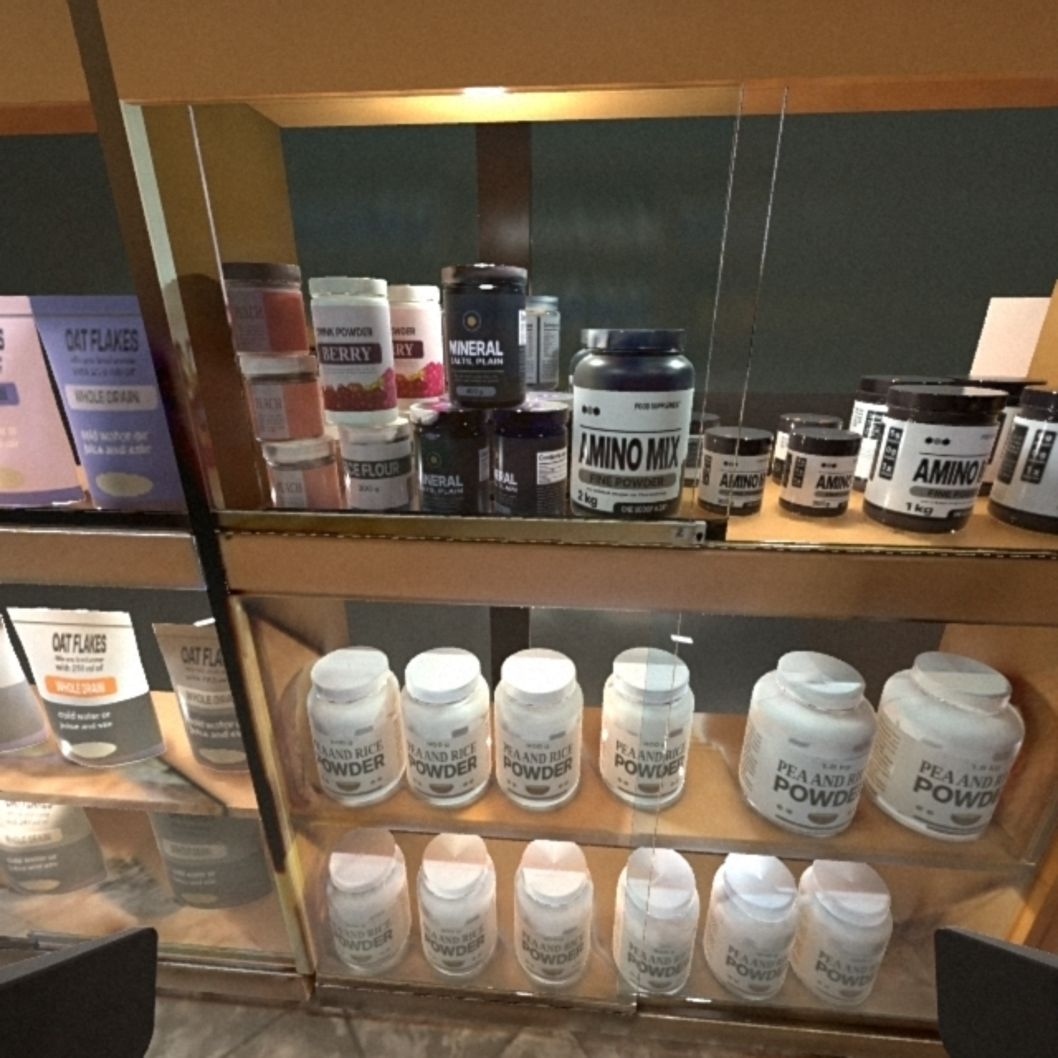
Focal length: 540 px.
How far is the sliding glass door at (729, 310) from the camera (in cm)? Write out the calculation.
True size ≈ 4.6 cm
Opposite edges: (714, 308), (756, 314)
Size in pixels = √((756 - 714)² + (314 - 308)²) = 42 px
Depth = focal length · true size / size in pixels = 540 · 4.6 / 42 = 59.1 cm
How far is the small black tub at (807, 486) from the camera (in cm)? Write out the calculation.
True size ≈ 8.6 cm
Opposite edges: (811, 517), (822, 456)
Size in pixels = √((822 - 811)² + (517 - 456)²) = 62 px
Depth = focal length · true size / size in pixels = 540 · 8.6 / 62 = 74.9 cm
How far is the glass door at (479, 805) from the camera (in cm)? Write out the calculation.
True size ≈ 61.5 cm
Opposite edges: (278, 798), (657, 813)
Size in pixels = √((657 - 278)² + (813 - 798)²) = 379 px
Depth = focal length · true size / size in pixels = 540 · 61.5 / 379 = 87.6 cm
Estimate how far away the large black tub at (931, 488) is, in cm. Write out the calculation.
True size ≈ 15.8 cm
Opposite edges: (915, 533), (943, 410)
Size in pixels = √((943 - 915)² + (533 - 410)²) = 126 px
Depth = focal length · true size / size in pixels = 540 · 15.8 / 126 = 67.7 cm
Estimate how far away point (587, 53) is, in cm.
50.1
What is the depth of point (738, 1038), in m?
1.007
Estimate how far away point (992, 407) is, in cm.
63.3
